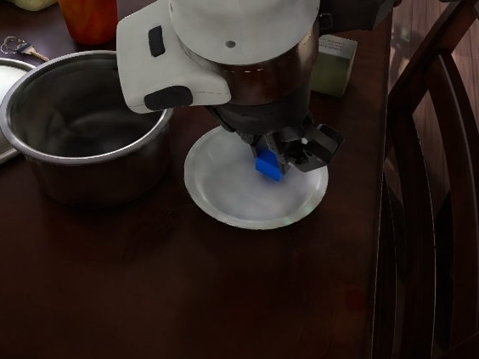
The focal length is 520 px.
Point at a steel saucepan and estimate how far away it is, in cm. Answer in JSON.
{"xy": [113, 154], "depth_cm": 43.0}
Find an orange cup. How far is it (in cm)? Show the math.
Location: (85, 12)
Opposite edges: (62, 11), (117, 2)
Apparent size = sqrt((117 - 62)^2 + (11 - 2)^2) = 56 px
True size: about 6.6 cm
Distance from the camera = focal length * true size / apparent size = 520 * 6.6 / 56 = 61.3 cm
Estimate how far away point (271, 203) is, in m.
0.50
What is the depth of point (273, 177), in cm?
51.3
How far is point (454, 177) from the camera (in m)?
0.50
